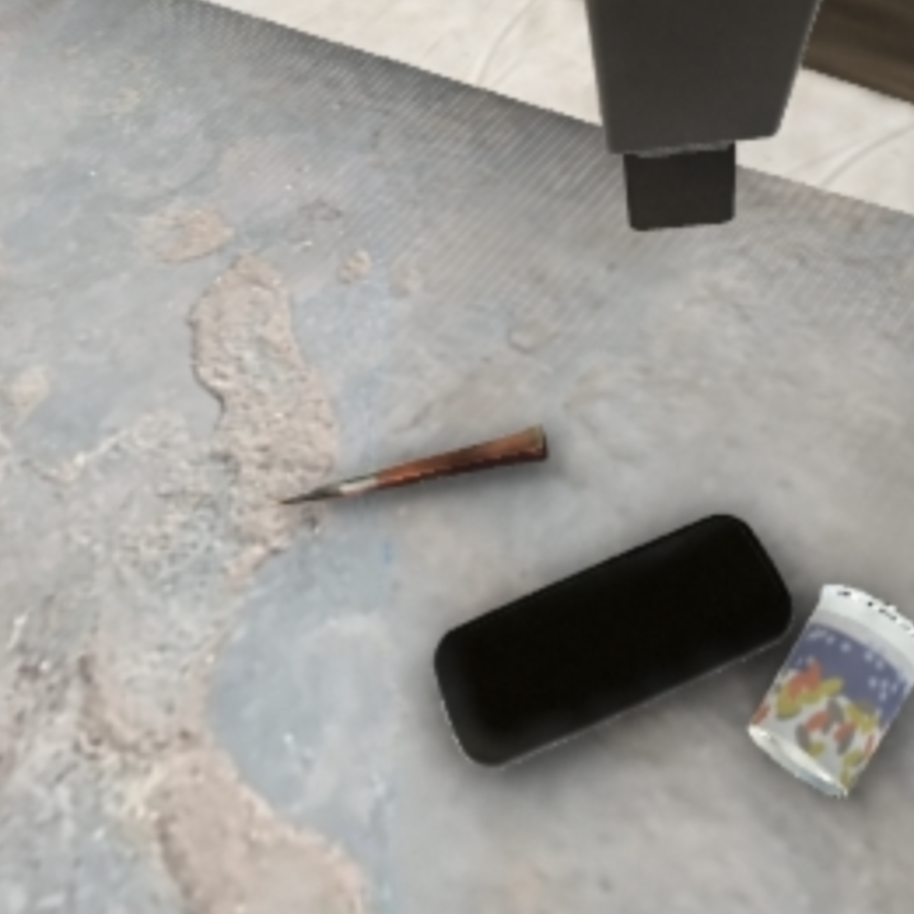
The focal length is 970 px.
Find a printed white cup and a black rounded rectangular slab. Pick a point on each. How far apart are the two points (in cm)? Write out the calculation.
Printed white cup: pixel (856, 695), depth ≈ 26.5 cm
Black rounded rectangular slab: pixel (527, 705), depth ≈ 29.5 cm
Difference across the image ≈ 9.1 cm
Depth difference = 29.5 − 26.5 = 3.0 cm
Total distance = √(difference across the image² + depth difference²) = √(9.1² + 3.0²) = 9.6 cm
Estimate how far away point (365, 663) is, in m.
0.326
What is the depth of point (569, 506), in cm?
34.9
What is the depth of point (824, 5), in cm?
43.3
